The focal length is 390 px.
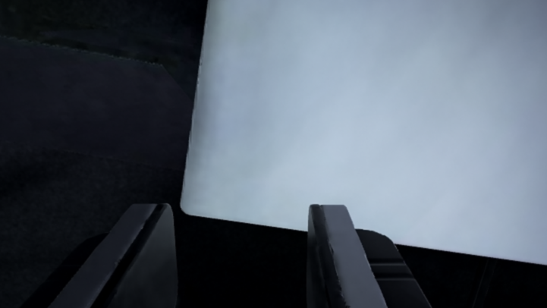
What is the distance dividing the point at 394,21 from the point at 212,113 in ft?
0.223

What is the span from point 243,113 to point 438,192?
0.260 ft

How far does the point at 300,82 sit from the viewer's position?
0.435ft

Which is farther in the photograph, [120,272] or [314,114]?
[314,114]

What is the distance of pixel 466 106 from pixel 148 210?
11.9cm

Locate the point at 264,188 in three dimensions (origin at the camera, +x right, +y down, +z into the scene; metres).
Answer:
(-0.003, 0.013, 0.141)

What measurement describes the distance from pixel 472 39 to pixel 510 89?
0.024 m

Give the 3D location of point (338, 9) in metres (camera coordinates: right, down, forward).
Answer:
(0.021, -0.047, 0.127)

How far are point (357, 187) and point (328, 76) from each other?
4.2cm

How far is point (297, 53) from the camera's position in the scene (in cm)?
13.0

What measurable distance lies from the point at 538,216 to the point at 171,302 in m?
0.148

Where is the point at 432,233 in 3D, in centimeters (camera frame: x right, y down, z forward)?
(6.2, 3.1, 15.2)

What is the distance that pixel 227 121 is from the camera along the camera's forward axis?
134 mm

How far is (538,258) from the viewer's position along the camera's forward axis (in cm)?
16.0

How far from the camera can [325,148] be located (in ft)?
0.457

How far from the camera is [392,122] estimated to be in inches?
5.47

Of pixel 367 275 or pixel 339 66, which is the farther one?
pixel 339 66

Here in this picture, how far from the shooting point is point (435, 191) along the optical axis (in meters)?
0.148

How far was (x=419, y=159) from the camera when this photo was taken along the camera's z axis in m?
0.144

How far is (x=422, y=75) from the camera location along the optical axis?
0.445ft

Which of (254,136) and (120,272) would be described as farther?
(254,136)
